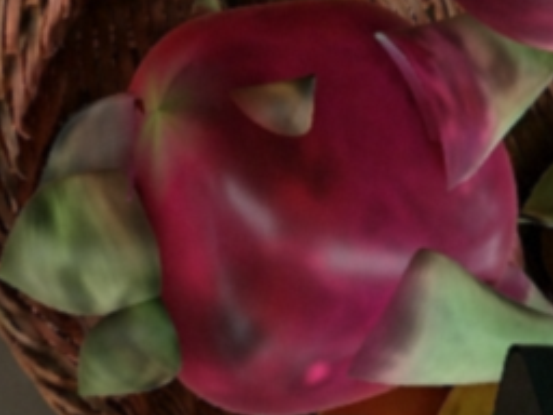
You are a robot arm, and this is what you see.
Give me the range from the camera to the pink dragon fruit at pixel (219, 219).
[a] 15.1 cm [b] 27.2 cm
b
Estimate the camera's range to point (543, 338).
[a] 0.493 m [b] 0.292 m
b
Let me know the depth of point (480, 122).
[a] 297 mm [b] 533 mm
a
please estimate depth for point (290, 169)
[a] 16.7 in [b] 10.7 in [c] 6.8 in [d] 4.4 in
b
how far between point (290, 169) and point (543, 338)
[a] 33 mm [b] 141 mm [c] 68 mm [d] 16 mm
c
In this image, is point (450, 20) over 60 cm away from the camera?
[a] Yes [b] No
b
